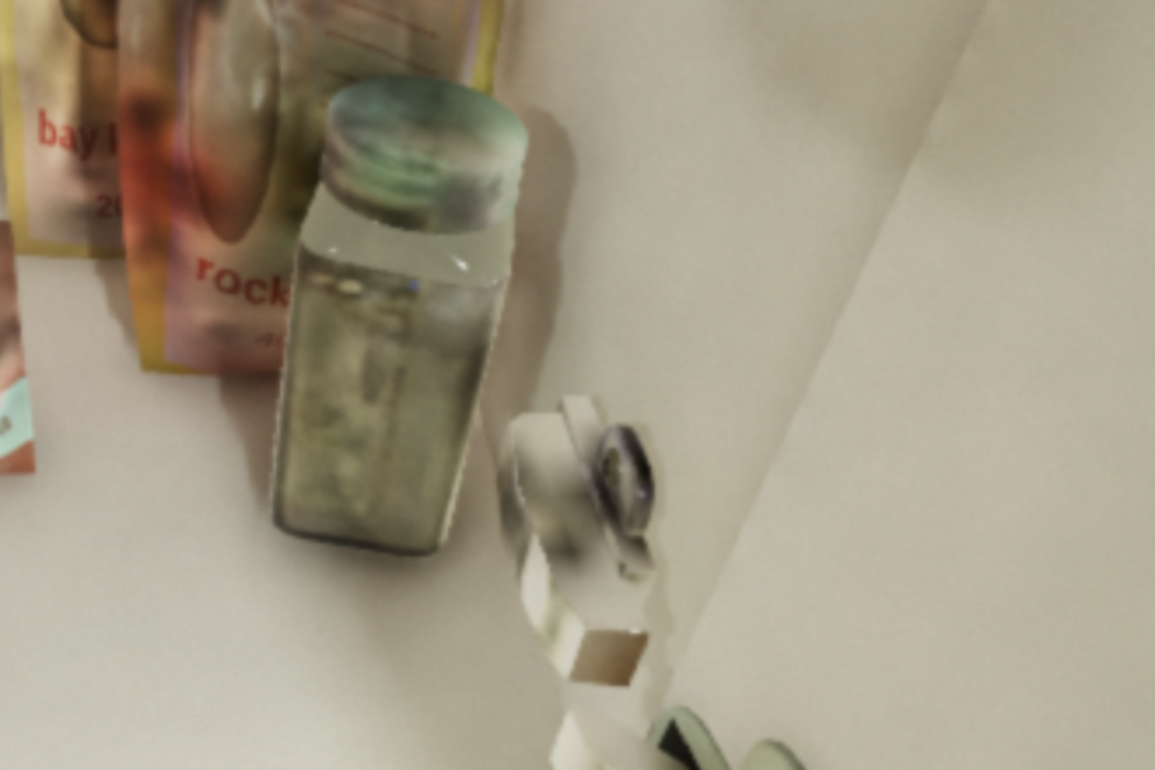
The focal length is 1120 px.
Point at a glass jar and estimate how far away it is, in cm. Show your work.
Location: (376, 421)
Edges: (283, 359), (482, 388)
Size in the image = sqrt((482 - 283)^2 + (388 - 359)^2) = 201 px
Actual size ≈ 4.7 cm
Depth = focal length * actual size / size in the image = 1120 * 4.7 / 201 = 26.2 cm
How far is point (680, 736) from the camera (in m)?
0.18
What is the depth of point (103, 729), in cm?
24.9
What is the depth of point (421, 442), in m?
0.27
